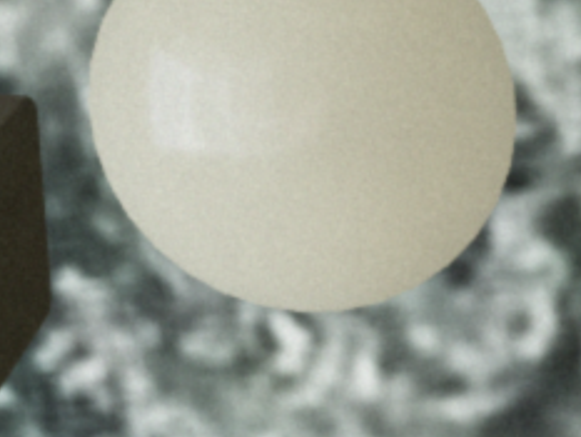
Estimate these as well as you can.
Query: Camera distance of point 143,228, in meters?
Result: 0.143m
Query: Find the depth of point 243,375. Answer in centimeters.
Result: 14.7cm
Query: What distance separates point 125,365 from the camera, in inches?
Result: 5.8in
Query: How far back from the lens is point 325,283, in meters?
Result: 0.139m
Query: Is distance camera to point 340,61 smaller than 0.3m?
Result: Yes
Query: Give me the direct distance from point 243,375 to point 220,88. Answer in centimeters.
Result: 2.5cm
